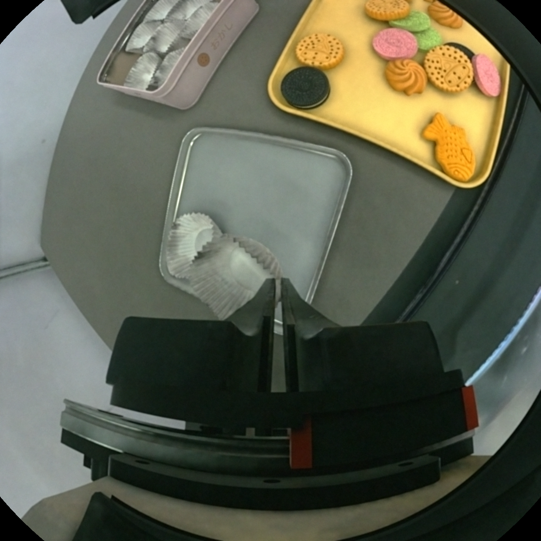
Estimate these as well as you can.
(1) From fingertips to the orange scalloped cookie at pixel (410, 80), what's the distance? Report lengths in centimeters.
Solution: About 20.7 cm
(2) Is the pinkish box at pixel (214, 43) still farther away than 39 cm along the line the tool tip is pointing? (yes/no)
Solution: No
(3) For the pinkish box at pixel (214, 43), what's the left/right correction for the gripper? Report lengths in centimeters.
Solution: Left by 6.8 cm
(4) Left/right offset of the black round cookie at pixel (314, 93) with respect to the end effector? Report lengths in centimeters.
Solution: Right by 3.4 cm
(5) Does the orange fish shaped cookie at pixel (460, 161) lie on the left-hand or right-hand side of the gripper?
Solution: Right
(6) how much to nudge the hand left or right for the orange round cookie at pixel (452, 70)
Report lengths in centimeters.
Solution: Right by 15.6 cm
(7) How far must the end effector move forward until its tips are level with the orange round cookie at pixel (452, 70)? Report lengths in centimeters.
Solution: About 13.2 cm
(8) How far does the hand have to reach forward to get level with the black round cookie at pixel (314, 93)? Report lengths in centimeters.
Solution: About 14.9 cm
